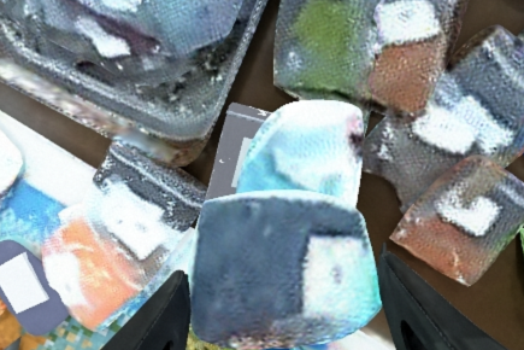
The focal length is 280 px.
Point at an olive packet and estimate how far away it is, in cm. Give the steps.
Position in the image: (341, 3)
Endpoints: (277, 21), (378, 34)
Size in the image = √((378 - 277)² + (34 - 21)²) = 102 px
Real size ≈ 5.1 cm
Distance = focal length × real size / size in the image = 280 × 5.1 / 102 = 14.0 cm
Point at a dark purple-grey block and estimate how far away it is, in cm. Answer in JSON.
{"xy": [42, 302], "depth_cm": 14.9}
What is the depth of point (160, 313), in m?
0.074
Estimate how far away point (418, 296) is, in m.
0.070
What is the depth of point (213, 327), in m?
0.096
